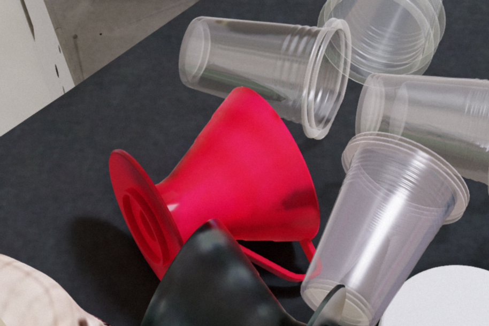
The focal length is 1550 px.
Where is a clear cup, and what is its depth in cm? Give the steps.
Location: (293, 84)
Edge pixels: (191, 22), (346, 87)
Size in the image = sqrt((346 - 191)^2 + (87 - 22)^2) = 168 px
Physical size: about 9.6 cm
Distance = focal length * physical size / size in the image = 1550 * 9.6 / 168 = 88.6 cm
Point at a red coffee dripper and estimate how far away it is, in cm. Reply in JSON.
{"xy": [233, 171], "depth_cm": 76.9}
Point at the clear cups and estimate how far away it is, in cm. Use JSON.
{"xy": [407, 206], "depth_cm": 78.5}
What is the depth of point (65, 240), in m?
0.824
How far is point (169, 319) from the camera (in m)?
0.714
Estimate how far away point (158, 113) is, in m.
0.877
